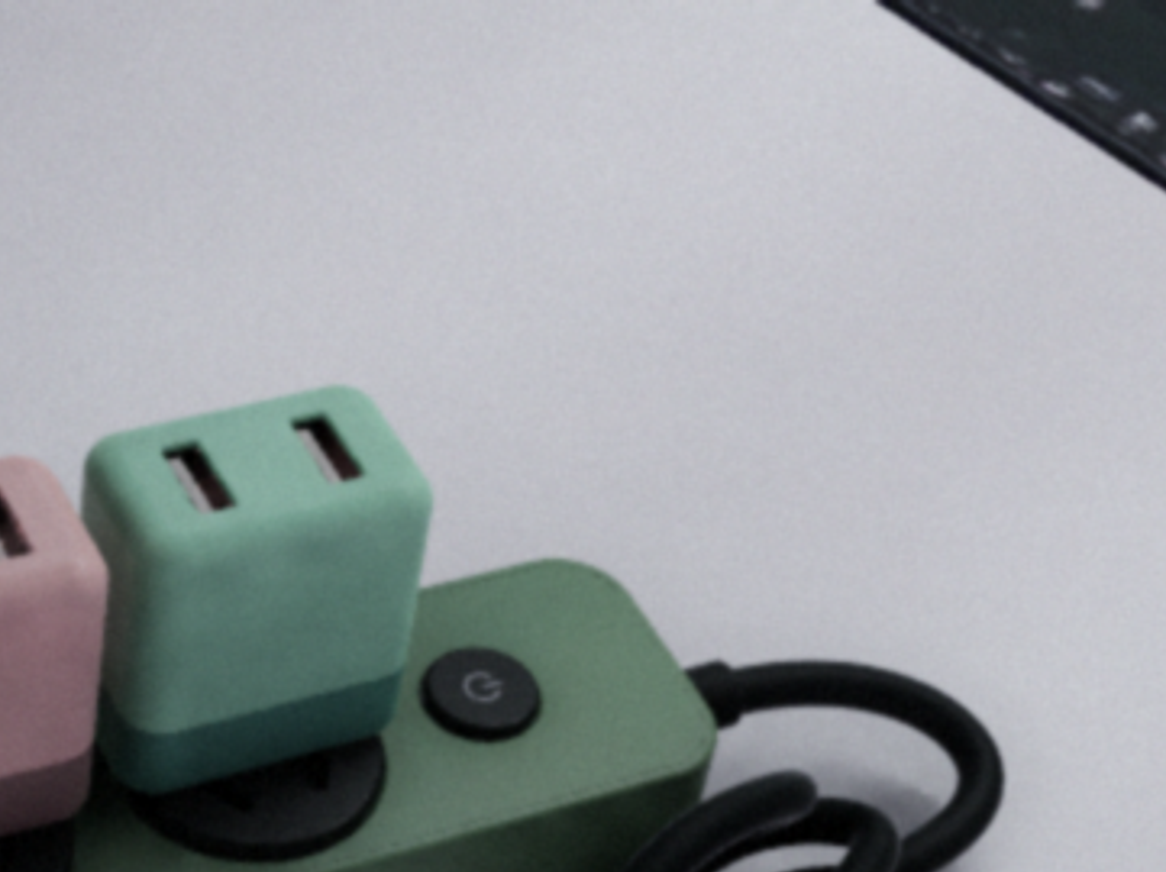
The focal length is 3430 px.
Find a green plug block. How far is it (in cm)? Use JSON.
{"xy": [201, 608], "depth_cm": 43.0}
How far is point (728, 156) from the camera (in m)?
0.634
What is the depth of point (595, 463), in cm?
56.8
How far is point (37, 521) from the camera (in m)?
0.421
